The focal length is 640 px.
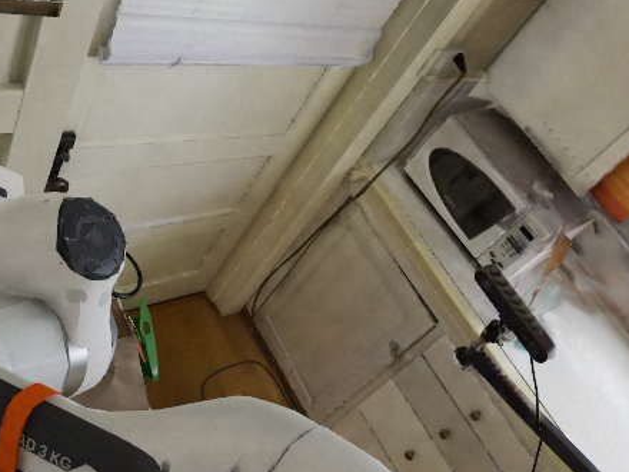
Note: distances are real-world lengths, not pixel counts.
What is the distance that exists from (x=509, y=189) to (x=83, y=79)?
1135 millimetres

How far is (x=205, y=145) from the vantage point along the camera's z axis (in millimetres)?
1701

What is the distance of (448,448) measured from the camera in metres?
1.911

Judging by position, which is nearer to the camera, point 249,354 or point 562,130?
point 562,130

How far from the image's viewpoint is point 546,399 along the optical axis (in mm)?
1710

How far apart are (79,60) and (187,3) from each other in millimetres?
279

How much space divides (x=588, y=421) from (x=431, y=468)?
0.503 meters

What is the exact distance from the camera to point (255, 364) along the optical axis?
2426 millimetres

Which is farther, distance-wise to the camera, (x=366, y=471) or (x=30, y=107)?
(x=30, y=107)

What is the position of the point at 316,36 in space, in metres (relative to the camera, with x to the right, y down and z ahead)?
(0.006, -0.469, 1.517)

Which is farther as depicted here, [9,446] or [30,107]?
[30,107]

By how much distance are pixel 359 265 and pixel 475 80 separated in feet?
2.177

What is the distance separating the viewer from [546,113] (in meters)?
1.817

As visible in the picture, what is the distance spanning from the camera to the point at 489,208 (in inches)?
72.44

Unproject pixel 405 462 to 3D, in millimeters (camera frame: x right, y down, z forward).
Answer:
(294, 733, 2053)

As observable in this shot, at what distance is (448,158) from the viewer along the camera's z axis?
6.226 ft

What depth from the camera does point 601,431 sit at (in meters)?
1.738
